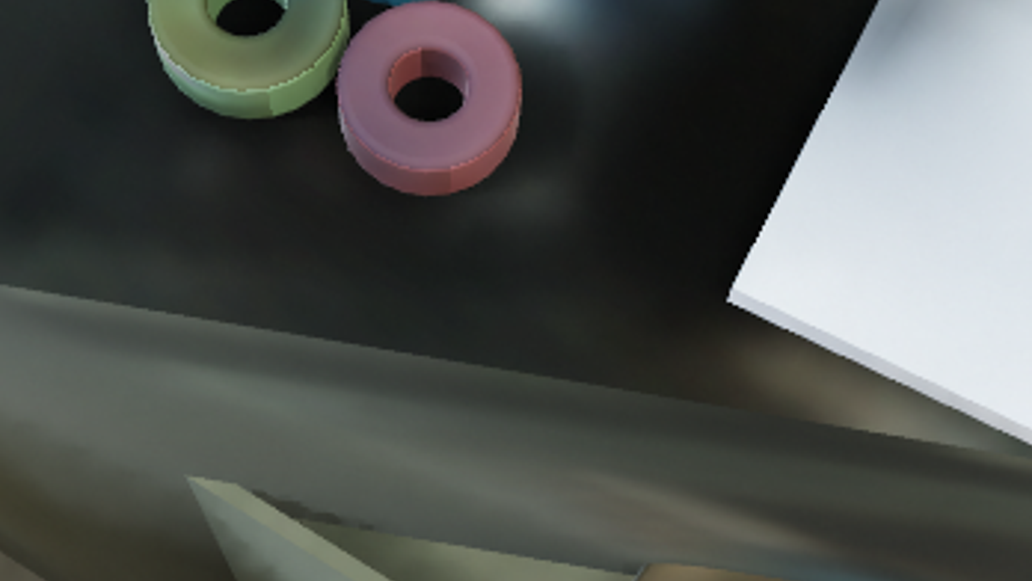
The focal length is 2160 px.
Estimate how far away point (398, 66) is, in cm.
40.9
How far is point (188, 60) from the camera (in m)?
0.405
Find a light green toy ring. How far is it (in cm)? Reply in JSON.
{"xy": [280, 69], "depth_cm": 40.5}
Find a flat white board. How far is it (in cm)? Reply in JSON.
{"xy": [932, 191], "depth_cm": 41.1}
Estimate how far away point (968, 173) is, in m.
0.412
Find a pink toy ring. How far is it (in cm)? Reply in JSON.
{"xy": [443, 42], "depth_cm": 40.8}
